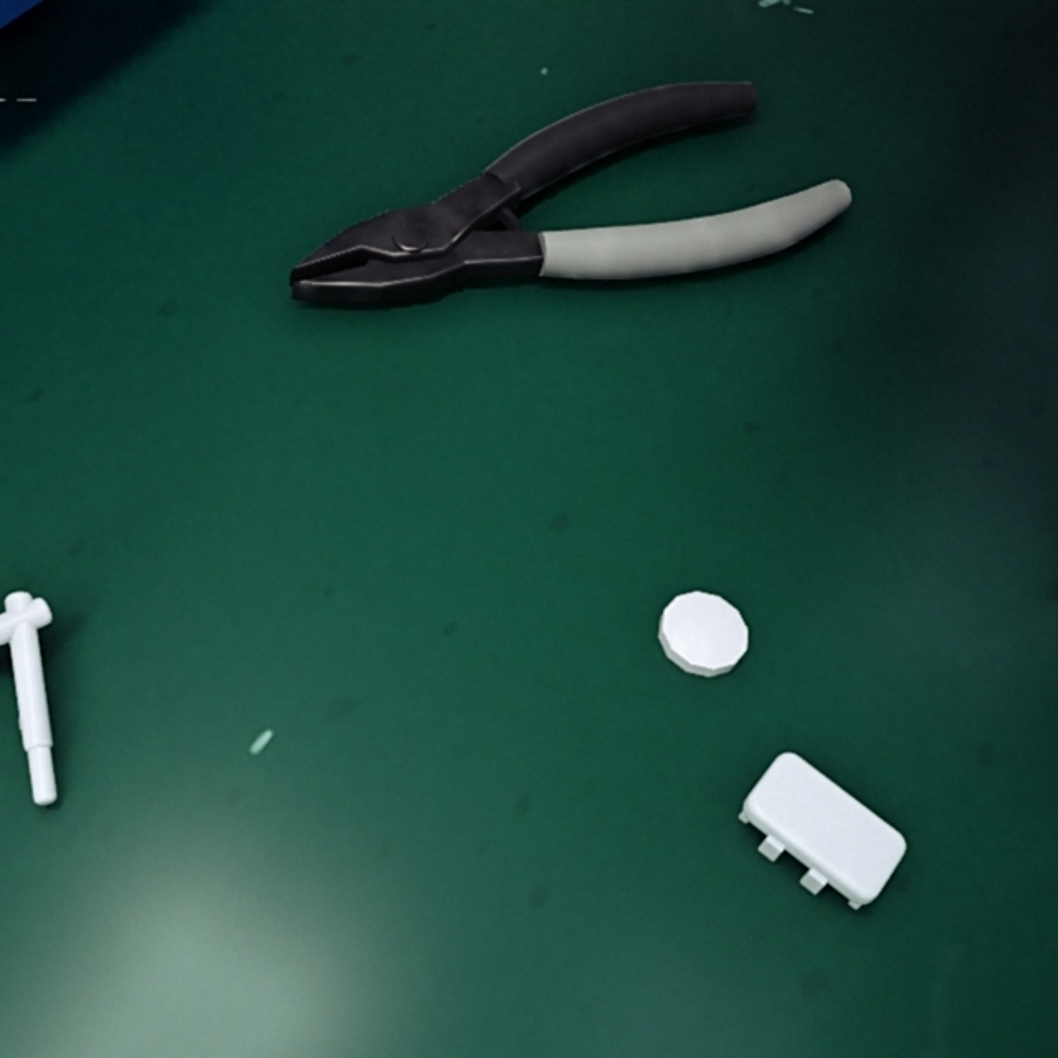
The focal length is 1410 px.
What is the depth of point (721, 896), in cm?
21.5
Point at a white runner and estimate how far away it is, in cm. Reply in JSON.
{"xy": [32, 678], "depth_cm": 20.4}
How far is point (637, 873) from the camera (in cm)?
21.5
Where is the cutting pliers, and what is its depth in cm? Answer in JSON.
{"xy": [455, 230], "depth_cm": 27.5}
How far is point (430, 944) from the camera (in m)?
0.202
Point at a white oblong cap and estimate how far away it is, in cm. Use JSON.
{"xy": [822, 824], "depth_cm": 21.8}
